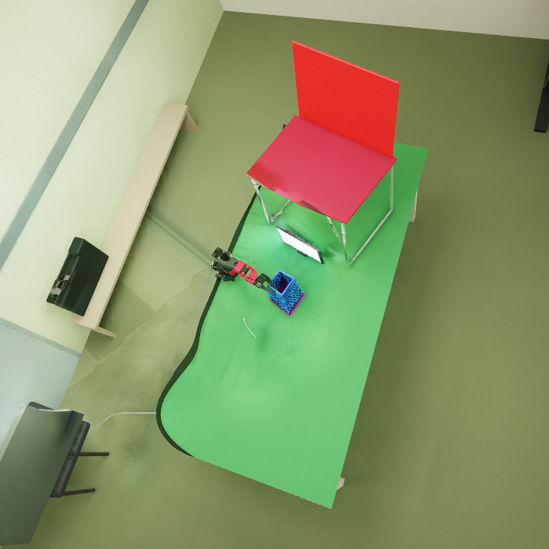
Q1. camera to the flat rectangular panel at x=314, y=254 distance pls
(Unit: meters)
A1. Depth: 2.45 m.

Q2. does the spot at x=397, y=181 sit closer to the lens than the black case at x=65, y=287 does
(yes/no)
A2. yes

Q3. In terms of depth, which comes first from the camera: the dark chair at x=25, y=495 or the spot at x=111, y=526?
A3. I'd say the dark chair at x=25, y=495.

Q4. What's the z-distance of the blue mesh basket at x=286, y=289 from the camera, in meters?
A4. It's roughly 2.34 m from the lens.

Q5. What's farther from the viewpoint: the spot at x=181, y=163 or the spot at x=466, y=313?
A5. The spot at x=181, y=163.

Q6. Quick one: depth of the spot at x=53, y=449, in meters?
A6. Roughly 2.68 m.

